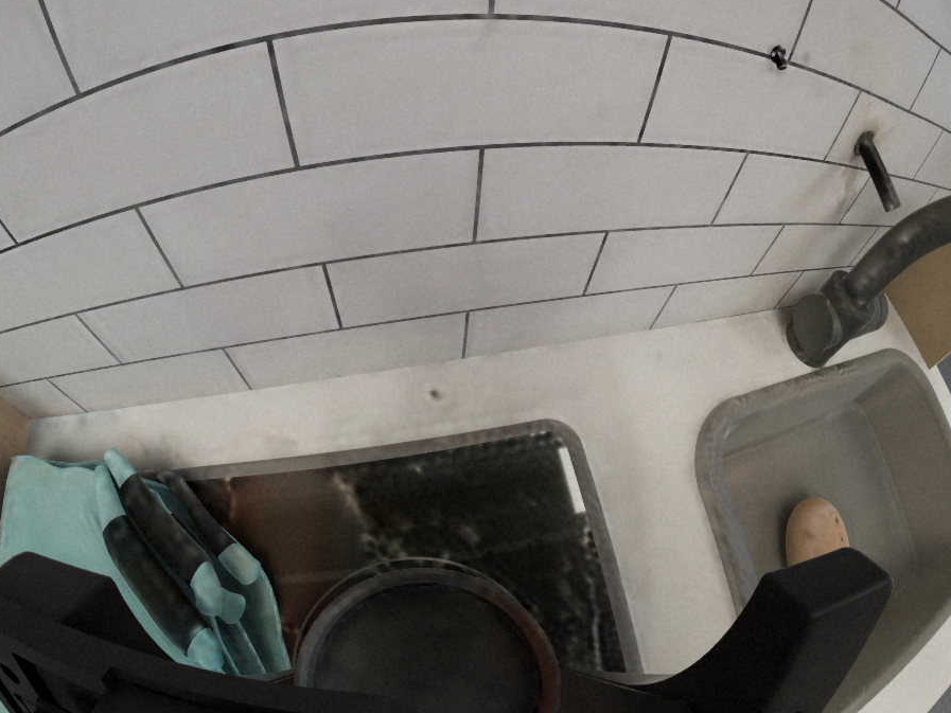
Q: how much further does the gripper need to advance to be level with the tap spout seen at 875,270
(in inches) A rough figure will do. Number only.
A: 2
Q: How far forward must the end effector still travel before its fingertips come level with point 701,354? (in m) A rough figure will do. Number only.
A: 0.10
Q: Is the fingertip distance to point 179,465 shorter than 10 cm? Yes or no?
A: No.
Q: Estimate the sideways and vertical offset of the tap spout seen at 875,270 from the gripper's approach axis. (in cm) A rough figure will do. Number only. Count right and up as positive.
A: (+21, +14)
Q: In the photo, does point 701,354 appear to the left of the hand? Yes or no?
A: No.
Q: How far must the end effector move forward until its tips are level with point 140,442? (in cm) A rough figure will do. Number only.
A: 7
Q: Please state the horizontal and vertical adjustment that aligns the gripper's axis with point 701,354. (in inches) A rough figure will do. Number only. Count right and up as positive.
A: (+5, +4)
